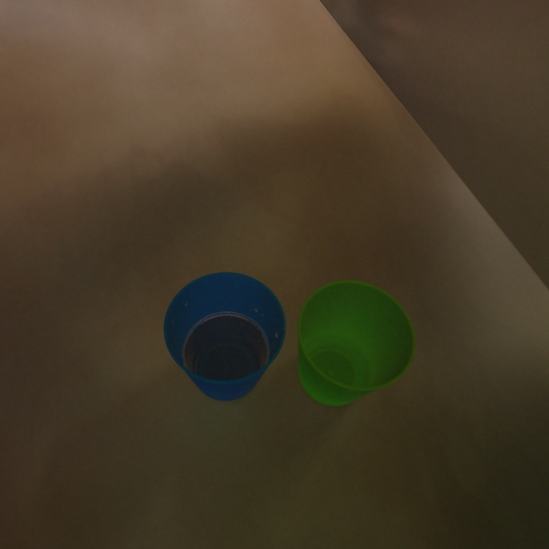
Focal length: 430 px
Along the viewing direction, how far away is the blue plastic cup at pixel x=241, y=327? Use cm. ~31.4 cm.
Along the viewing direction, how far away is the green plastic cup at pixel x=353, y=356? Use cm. ~34.6 cm.
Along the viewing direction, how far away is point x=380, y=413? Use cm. ~32.5 cm.
